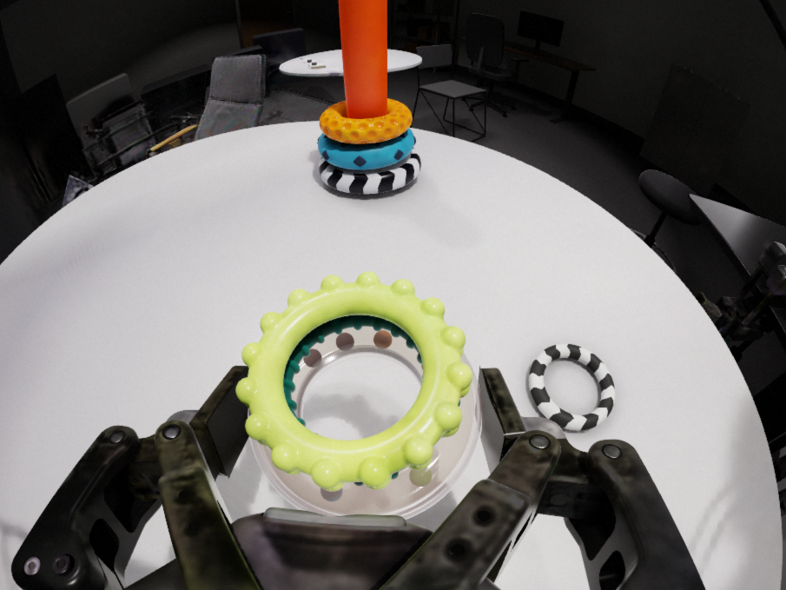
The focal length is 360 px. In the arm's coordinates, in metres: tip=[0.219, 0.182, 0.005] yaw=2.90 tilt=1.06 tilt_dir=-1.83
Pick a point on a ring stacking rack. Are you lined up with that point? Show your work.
Ring stacking rack: at (353, 13)
Where the gripper would land if lowered straight down: (372, 432)
Gap right in the picture ~ -0.030 m
Gap up in the picture ~ 0.251 m
Picture right, in the arm's axes = (cos(yaw), sin(yaw)) = (cos(2.90), sin(2.90)) = (-0.971, 0.239)
Picture up, in the arm's axes = (-sin(yaw), cos(yaw)) = (-0.239, -0.971)
Move = gap right * picture right + gap up * picture up = -0.030 * (-0.971, 0.239) + 0.251 * (-0.239, -0.971) = (-0.031, -0.251) m
New position = tip + move = (0.219, 0.182) + (-0.031, -0.251) = (0.188, -0.069) m
Length of the move = sqrt((-0.031)**2 + (-0.251)**2) = 0.253 m
Lined up (within 0.02 m)? 0.253 >= 0.02, so no
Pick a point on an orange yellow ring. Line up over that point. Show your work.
Orange yellow ring: at (396, 120)
Where the gripper would land if lowered straight down: (372, 432)
Gap right in the picture ~ 0.007 m
Gap up in the picture ~ 0.245 m
Picture right, in the arm's axes = (cos(yaw), sin(yaw)) = (cos(2.90), sin(2.90)) = (-0.971, 0.239)
Picture up, in the arm's axes = (-sin(yaw), cos(yaw)) = (-0.239, -0.971)
Move = gap right * picture right + gap up * picture up = 0.007 * (-0.971, 0.239) + 0.245 * (-0.239, -0.971) = (-0.065, -0.236) m
New position = tip + move = (0.219, 0.182) + (-0.065, -0.236) = (0.154, -0.054) m
Length of the move = sqrt((-0.065)**2 + (-0.236)**2) = 0.245 m
Lined up before moving (within 0.02 m)? 0.245 >= 0.02, so no
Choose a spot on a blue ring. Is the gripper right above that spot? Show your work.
Blue ring: at (402, 146)
Where the gripper would land if lowered straight down: (372, 432)
Gap right in the picture ~ 0.012 m
Gap up in the picture ~ 0.246 m
Picture right, in the arm's axes = (cos(yaw), sin(yaw)) = (cos(2.90), sin(2.90)) = (-0.971, 0.239)
Picture up, in the arm's axes = (-sin(yaw), cos(yaw)) = (-0.239, -0.971)
Move = gap right * picture right + gap up * picture up = 0.012 * (-0.971, 0.239) + 0.246 * (-0.239, -0.971) = (-0.070, -0.236) m
New position = tip + move = (0.219, 0.182) + (-0.070, -0.236) = (0.149, -0.054) m
Length of the move = sqrt((-0.070)**2 + (-0.236)**2) = 0.246 m
Lined up (within 0.02 m)? 0.246 >= 0.02, so no
